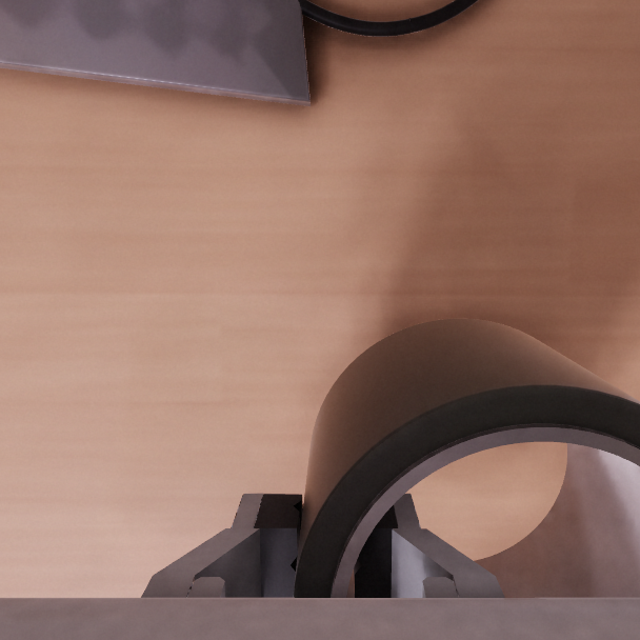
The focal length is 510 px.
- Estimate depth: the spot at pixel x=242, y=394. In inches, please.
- The depth is 7.7in.
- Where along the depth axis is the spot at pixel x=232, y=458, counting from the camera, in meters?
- 0.201m or so.
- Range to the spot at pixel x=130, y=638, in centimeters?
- The depth is 7.3cm.
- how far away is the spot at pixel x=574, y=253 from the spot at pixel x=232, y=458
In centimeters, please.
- That's roughly 15.1cm.
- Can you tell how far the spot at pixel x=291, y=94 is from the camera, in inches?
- 6.5in or so.
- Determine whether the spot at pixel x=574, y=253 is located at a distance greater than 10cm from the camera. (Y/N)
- Y
